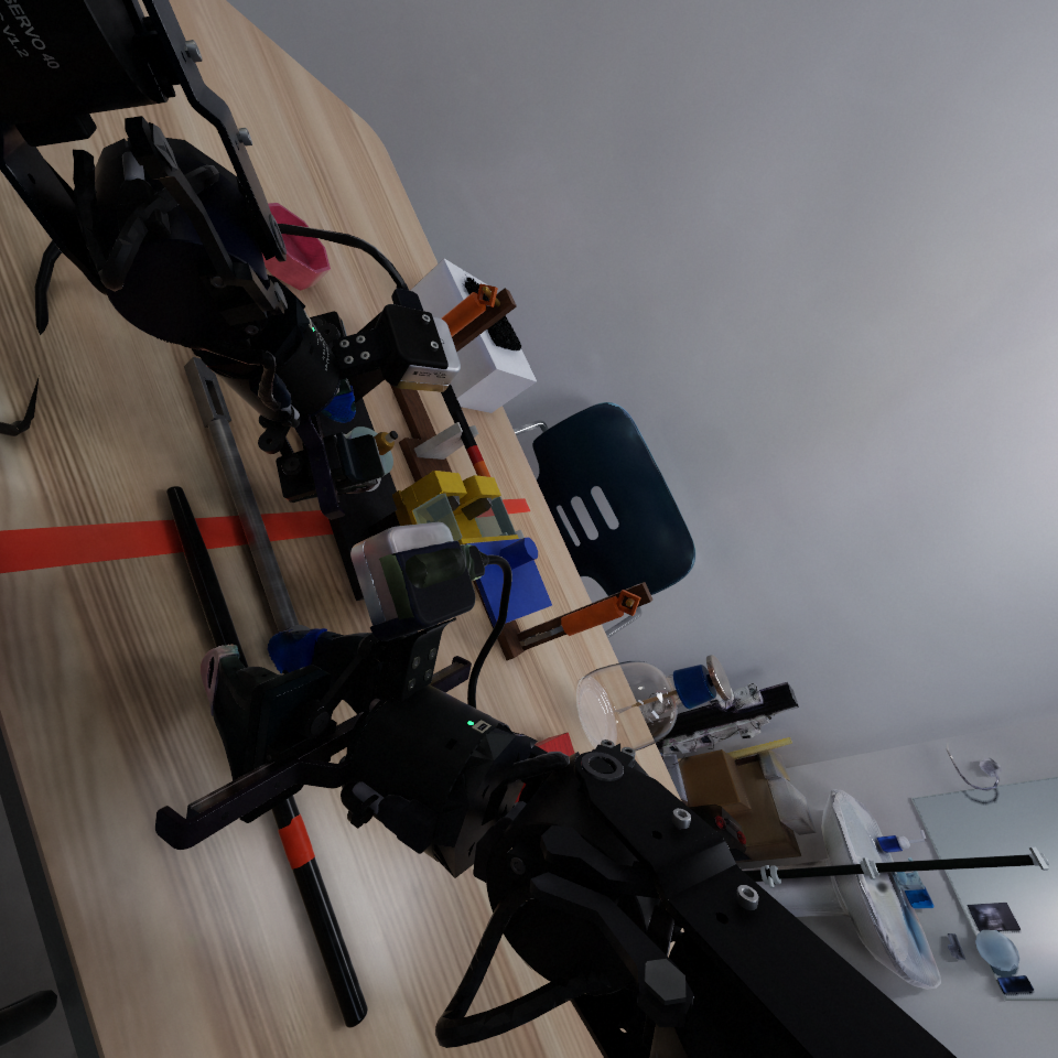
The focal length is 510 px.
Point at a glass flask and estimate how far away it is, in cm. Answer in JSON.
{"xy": [639, 711], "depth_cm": 52.6}
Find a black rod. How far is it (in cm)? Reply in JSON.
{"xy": [303, 856], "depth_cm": 26.0}
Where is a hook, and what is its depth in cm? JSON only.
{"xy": [585, 614], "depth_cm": 44.6}
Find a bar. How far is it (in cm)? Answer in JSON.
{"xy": [207, 389], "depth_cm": 33.1}
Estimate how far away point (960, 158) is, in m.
0.903
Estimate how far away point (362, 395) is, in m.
0.442
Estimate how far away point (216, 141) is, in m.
0.467
